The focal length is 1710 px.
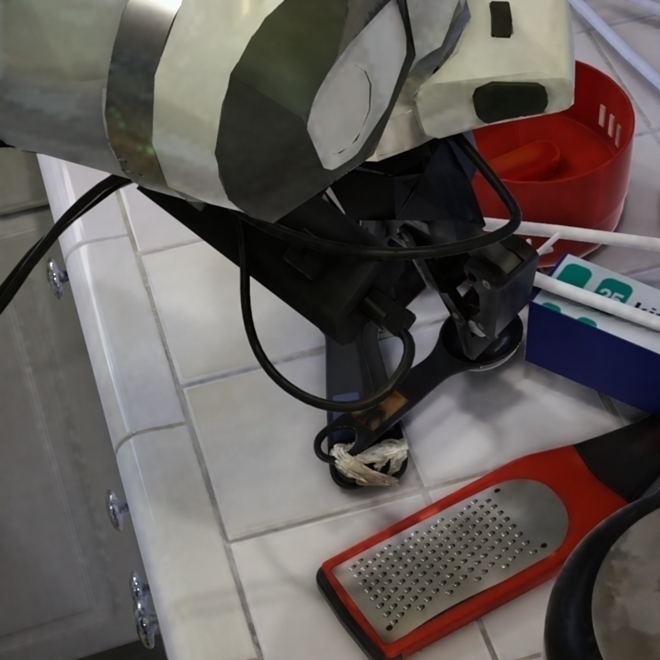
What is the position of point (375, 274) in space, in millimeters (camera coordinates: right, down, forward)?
(18, -22, 687)

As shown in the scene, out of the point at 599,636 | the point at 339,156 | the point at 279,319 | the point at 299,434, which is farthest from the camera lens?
the point at 279,319

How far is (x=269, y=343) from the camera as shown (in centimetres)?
95.3

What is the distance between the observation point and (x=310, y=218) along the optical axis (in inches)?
27.69

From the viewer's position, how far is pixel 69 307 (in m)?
1.444

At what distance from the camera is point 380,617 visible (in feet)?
2.645

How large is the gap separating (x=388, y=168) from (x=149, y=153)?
0.533 feet

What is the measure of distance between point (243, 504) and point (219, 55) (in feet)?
1.139

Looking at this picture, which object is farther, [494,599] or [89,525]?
[89,525]

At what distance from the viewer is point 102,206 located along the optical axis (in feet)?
3.417

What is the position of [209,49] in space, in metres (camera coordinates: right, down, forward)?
(-0.041, -0.095, 0.581)

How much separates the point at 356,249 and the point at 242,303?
0.055 m

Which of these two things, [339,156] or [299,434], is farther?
[299,434]

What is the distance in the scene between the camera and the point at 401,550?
0.831 m

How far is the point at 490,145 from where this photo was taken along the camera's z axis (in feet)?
3.329

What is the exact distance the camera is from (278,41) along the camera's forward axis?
58.2 cm

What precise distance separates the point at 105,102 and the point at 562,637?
0.283 m
